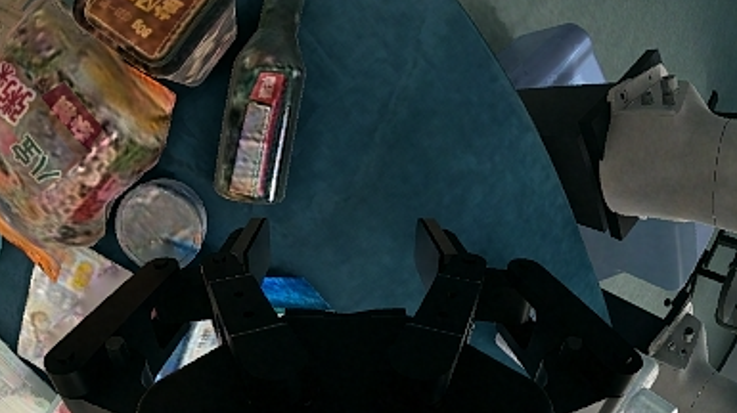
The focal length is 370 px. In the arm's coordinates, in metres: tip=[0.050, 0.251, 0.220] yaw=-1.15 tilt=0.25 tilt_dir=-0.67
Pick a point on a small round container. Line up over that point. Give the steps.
Small round container: at (169, 224)
Where the gripper would land: (304, 187)
Error right in the image ~ -0.099 m
Error up in the image ~ -0.019 m
Image right, in the arm's axes = (cos(yaw), sin(yaw)) = (cos(-1.15), sin(-1.15)) = (0.408, -0.913)
Image up, in the arm's axes = (-sin(yaw), cos(yaw)) = (0.913, 0.408)
Move = error right * image right + error up * image up = -0.099 * (0.408, -0.913) + (-0.019) * (0.913, 0.408) = (-0.058, 0.083) m
New position = tip + move = (0.050, 0.251) + (-0.058, 0.083) = (-0.008, 0.334) m
Distance to move = sqrt((-0.058)**2 + 0.083**2) = 0.101 m
Lined up before the move (within 0.02 m)? 0.101 >= 0.02, so no
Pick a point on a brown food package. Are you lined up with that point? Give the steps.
Brown food package: at (169, 29)
Where the gripper would land: (304, 187)
Error right in the image ~ -0.075 m
Error up in the image ~ 0.092 m
Image right, in the arm's axes = (cos(yaw), sin(yaw)) = (cos(-1.15), sin(-1.15)) = (0.408, -0.913)
Image up, in the arm's axes = (-sin(yaw), cos(yaw)) = (0.913, 0.408)
Move = error right * image right + error up * image up = -0.075 * (0.408, -0.913) + 0.092 * (0.913, 0.408) = (0.053, 0.106) m
New position = tip + move = (0.050, 0.251) + (0.053, 0.106) = (0.103, 0.357) m
Distance to move = sqrt(0.053**2 + 0.106**2) = 0.119 m
Lined up (within 0.02 m)? 0.119 >= 0.02, so no
